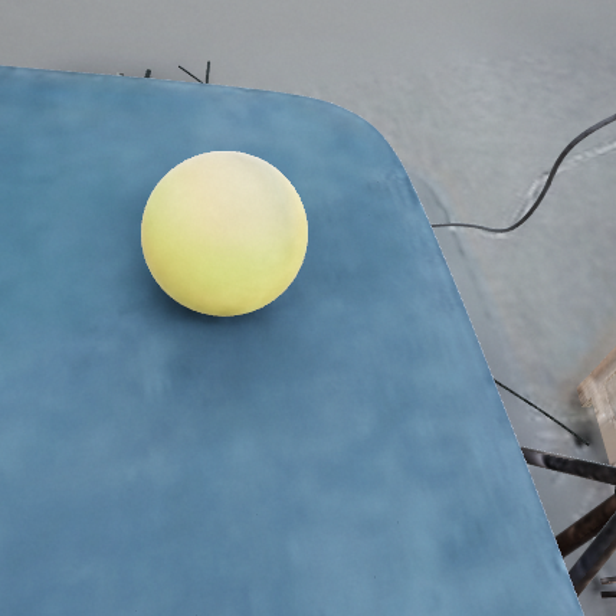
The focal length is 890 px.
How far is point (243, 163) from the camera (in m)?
0.33
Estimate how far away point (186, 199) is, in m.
0.31
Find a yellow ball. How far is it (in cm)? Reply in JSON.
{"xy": [235, 236], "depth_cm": 31.0}
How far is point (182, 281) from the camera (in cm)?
31.7
